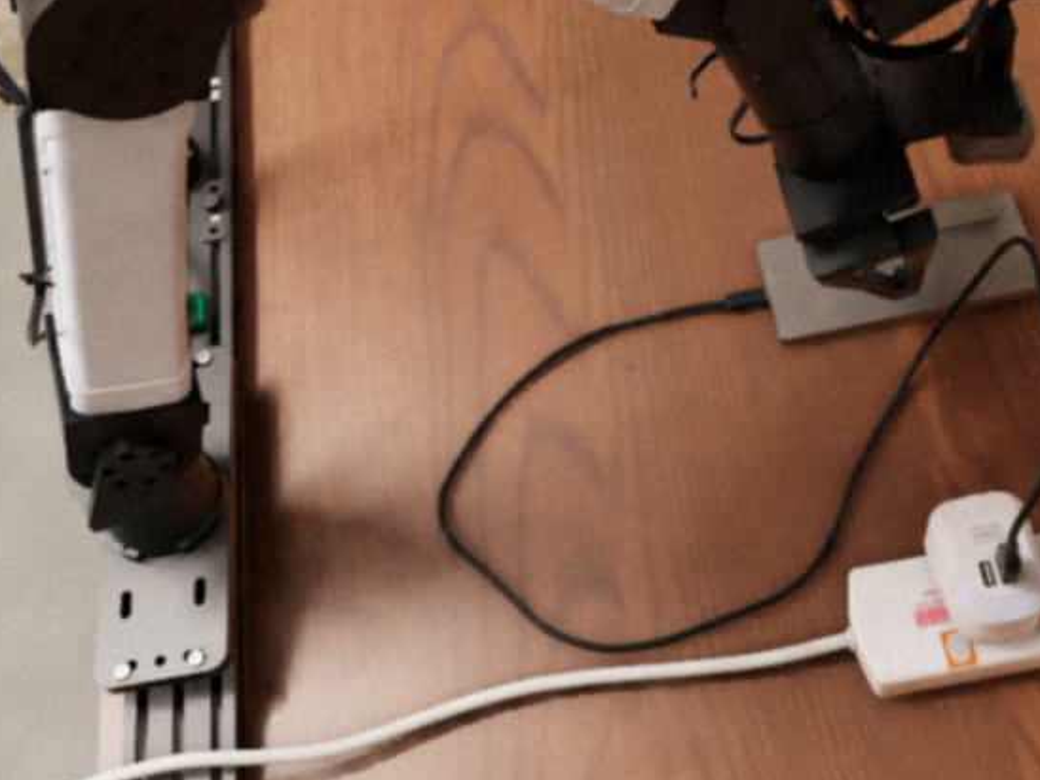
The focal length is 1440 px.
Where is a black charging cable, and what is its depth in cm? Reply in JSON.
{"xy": [913, 363], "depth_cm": 82.1}
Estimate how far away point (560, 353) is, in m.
0.86
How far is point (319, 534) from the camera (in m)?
0.82
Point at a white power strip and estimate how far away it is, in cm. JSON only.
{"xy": [911, 644], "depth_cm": 72.7}
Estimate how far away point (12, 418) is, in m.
1.77
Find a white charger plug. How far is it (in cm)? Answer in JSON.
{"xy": [1002, 619], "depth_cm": 69.8}
